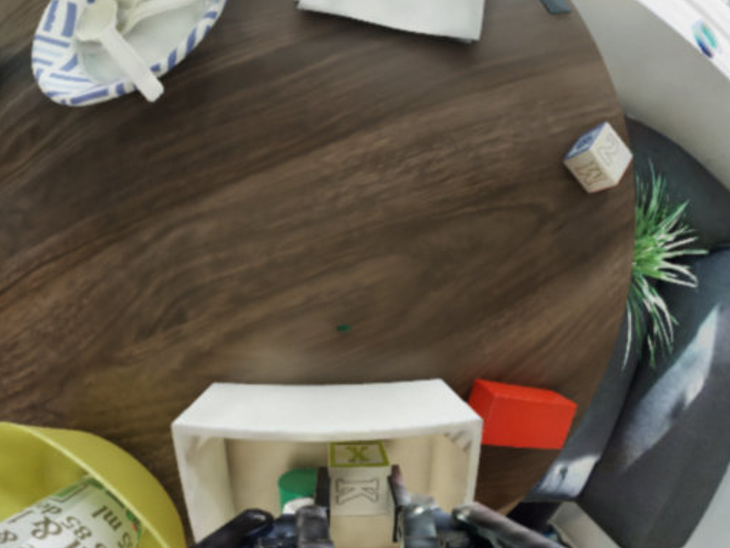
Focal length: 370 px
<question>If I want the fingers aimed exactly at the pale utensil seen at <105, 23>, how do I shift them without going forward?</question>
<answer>Left: 17.4 centimeters, up: 27.6 centimeters</answer>
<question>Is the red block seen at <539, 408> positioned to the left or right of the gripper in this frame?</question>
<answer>Right</answer>
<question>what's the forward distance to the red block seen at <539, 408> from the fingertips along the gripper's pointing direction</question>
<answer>0.8 centimeters</answer>
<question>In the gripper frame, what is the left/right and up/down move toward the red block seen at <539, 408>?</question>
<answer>Right: 10.0 centimeters, up: 2.9 centimeters</answer>
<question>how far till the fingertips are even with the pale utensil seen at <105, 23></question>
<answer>1.1 centimeters</answer>
